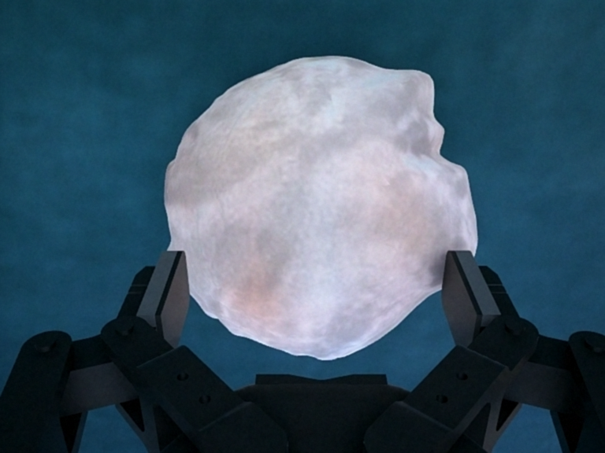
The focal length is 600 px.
pixel 452,380 camera depth = 0.132 m
sensor-to-pixel 604,387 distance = 0.137 m
greater camera distance (pixel 321,365, pixel 465,441) = pixel 321,365
distance from camera to pixel 79,27 = 0.247 m
more distant of pixel 560,12 / pixel 443,217 = pixel 560,12
